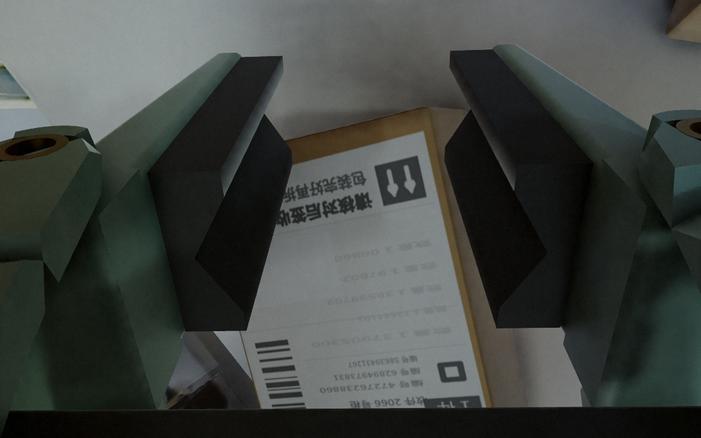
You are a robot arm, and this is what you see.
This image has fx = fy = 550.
need to line up on pixel x=399, y=386, how much each way
Give it in millimeters. Use signs: + is right and down.
11, 92

What distance along the pointing axis separates the jaws from pixel x=688, y=99? Give it in millimeters.
78

Give the depth of pixel x=399, y=386 relative to the camera. Give it in millimeters.
165

